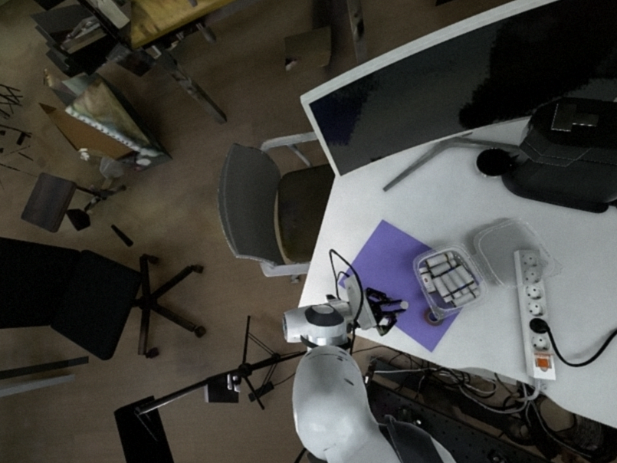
Determine the distance from the black power cable at (596, 356) to the large monitor at (595, 51). Give it in mm. Return JSON.
Answer:
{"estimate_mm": 693}
Distance, the office chair at (60, 297) to the white power strip at (532, 299)? Give it in mm. Return JSON.
Answer:
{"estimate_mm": 2062}
Is the large monitor at (595, 51) or is the white power strip at (532, 299) the farther one from the camera? Return JSON.
Answer:
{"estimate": "white power strip"}
Straight-line distance, the black coffee machine at (592, 146) to the surface at (490, 57)? Give it in mm. Return JSON.
Answer:
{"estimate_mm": 279}
Depth estimate for the black coffee machine at (592, 146), please. Give it in mm. Return JSON.
Answer:
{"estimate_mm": 703}
Is the black power cable at (596, 356) in front of the office chair at (60, 297), as seen from the camera? Return JSON.
Answer:
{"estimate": true}
